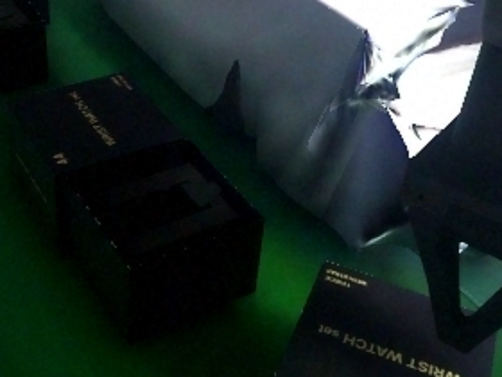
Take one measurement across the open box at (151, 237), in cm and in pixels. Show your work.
True size ~ 11.7 cm
Edges: (80, 268), (245, 198)
Apparent size = sqrt((245 - 80)**2 + (268 - 198)**2) = 179 px
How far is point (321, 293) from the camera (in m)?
0.42
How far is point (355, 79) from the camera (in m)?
0.49
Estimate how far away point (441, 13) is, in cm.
50.1
